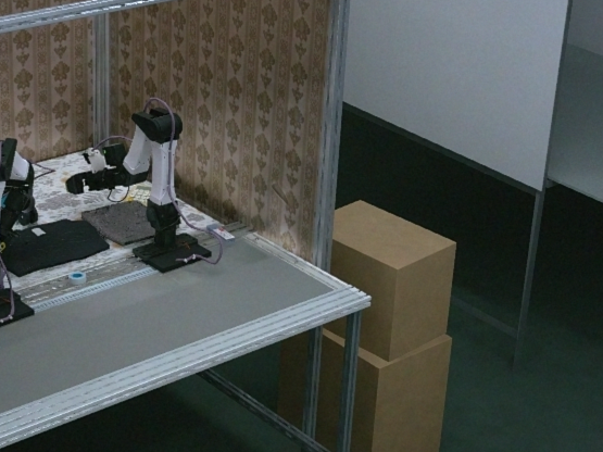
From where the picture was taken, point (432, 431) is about 4.9m away.
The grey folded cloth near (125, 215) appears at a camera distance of 4.6m.
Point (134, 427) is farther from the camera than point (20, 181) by 0.8m.
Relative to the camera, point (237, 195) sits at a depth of 4.7m.
